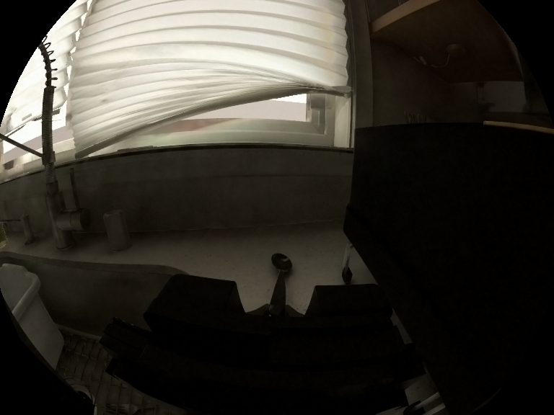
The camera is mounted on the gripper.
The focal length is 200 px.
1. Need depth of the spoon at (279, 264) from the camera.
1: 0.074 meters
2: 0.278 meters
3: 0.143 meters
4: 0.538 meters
2
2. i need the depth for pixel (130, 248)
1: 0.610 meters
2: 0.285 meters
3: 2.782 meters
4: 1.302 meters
2
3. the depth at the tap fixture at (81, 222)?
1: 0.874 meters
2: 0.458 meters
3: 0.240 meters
3
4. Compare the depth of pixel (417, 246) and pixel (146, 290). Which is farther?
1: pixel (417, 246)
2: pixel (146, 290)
2
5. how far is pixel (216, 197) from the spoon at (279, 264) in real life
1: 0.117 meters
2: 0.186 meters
2
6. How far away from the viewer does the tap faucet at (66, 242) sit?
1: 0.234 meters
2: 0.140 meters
1
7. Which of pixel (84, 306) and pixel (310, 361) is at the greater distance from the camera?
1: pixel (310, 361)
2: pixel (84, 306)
2
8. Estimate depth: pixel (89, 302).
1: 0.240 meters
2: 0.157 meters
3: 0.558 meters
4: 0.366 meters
1
